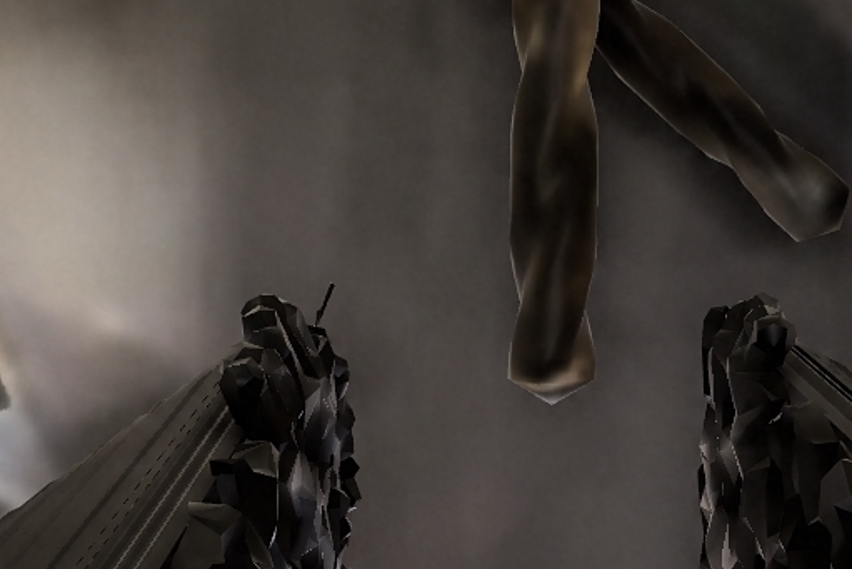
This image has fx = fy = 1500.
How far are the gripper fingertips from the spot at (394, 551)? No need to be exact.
about 2 inches
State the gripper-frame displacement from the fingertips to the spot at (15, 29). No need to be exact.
left 2 inches, up 0 inches, forward 2 inches
